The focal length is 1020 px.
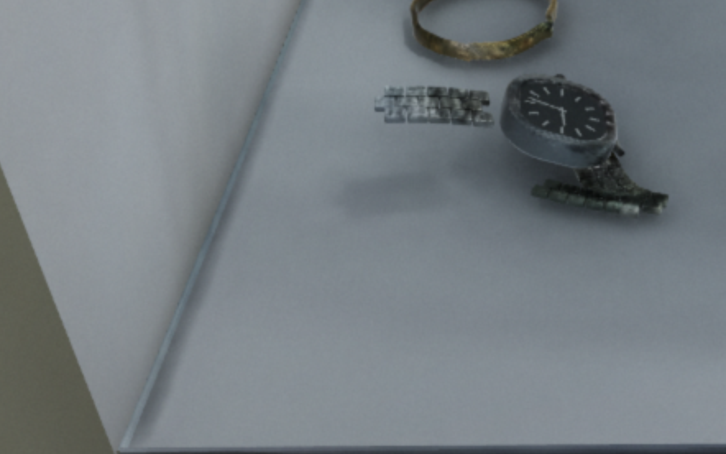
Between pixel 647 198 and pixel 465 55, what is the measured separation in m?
0.101

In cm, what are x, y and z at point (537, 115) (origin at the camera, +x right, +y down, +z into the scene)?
(5.3, -3.3, 30.0)

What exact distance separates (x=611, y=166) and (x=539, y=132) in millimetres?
29

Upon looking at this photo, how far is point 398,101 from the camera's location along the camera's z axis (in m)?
0.301

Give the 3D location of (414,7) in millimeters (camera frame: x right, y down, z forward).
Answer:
(21, -85, 389)

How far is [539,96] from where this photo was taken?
1.012ft

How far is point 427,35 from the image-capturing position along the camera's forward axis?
0.372m

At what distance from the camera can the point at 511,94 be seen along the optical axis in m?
0.304

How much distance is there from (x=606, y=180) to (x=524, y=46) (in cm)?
8.5

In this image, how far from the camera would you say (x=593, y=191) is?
11.69 inches

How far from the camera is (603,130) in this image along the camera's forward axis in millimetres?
302

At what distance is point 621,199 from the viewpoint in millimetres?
293

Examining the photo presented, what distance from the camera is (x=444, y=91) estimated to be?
0.306 m
